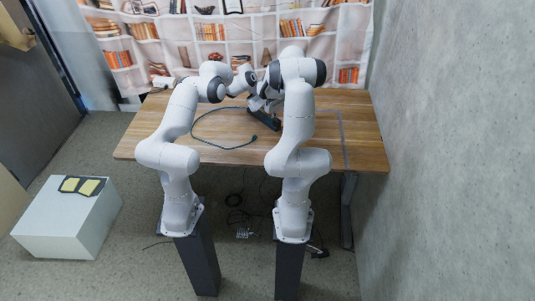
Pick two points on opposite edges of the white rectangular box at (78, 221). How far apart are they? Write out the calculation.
Actual size ≈ 55.5 cm
Edge pixels: (37, 193), (104, 239)
Size in the image = sqrt((104 - 37)^2 + (239 - 193)^2) = 81 px
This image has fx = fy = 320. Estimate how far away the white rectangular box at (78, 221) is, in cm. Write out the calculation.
Depth = focal length * actual size / size in the image = 320 * 55.5 / 81 = 219.3 cm
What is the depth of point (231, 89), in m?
1.667
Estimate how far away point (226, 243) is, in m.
2.286
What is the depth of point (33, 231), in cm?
200.1
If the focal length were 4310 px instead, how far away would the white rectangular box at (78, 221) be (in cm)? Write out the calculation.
Depth = focal length * actual size / size in the image = 4310 * 55.5 / 81 = 2953.1 cm
